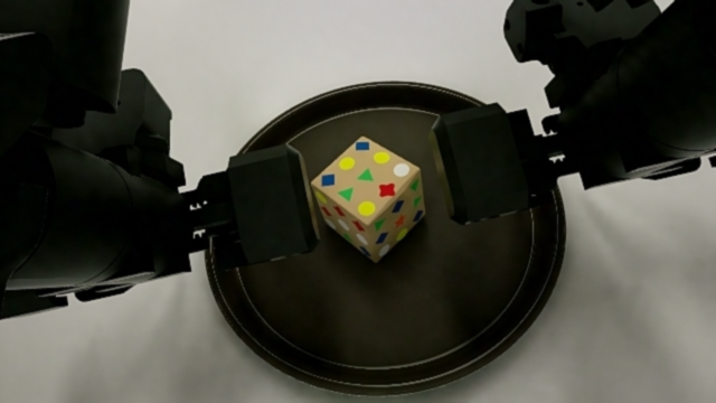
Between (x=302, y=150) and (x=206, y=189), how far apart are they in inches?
6.24

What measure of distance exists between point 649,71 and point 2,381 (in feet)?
1.43

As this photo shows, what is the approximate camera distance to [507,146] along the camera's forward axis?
24.2cm

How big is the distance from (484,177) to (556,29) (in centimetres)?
8.1

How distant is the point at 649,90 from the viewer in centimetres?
16.9

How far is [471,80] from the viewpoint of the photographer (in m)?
0.43

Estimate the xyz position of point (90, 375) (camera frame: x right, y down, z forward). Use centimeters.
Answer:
(-19.0, 12.4, 32.4)

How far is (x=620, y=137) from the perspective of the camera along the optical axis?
0.651 ft

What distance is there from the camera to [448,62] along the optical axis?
1.482ft

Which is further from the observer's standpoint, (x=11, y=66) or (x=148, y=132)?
(x=148, y=132)

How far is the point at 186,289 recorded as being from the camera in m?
0.35

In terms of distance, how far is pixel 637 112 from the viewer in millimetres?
180

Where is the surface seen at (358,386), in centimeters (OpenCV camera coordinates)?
(0.0, 11.3, 27.9)

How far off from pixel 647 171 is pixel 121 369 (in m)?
0.35

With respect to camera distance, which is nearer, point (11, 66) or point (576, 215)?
point (11, 66)

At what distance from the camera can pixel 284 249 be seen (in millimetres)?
246

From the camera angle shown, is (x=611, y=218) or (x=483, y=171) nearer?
(x=483, y=171)
